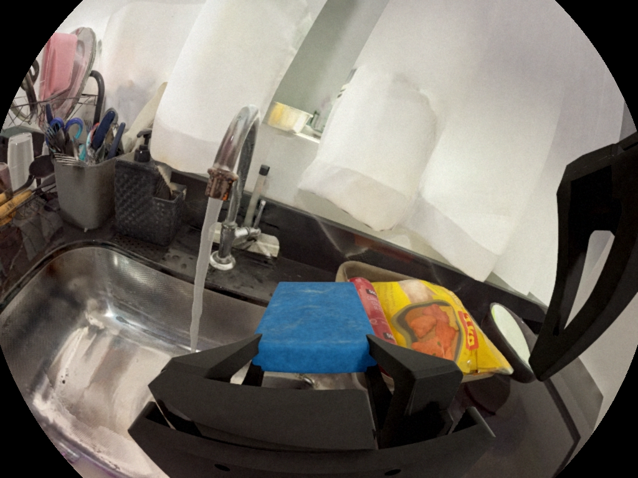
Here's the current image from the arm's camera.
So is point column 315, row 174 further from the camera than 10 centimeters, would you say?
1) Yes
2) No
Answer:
1)
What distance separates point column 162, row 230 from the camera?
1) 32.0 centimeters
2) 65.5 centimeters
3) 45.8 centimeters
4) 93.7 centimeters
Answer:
1)
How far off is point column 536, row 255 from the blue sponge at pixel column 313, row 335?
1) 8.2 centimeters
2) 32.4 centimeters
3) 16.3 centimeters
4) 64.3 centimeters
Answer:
4)
